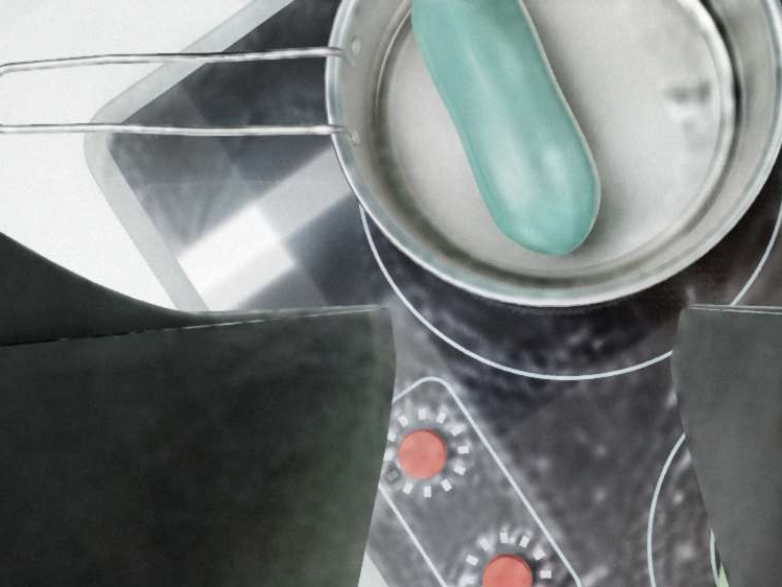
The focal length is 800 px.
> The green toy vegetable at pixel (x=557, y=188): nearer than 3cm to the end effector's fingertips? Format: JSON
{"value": false}
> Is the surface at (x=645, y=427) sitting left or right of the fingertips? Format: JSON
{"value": "right"}
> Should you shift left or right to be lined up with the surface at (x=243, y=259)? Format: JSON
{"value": "left"}
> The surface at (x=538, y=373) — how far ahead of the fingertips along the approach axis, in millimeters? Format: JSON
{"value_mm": 54}
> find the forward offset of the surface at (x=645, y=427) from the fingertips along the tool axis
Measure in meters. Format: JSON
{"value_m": 0.043}
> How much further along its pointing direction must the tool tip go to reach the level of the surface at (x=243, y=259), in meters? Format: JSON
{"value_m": 0.078}
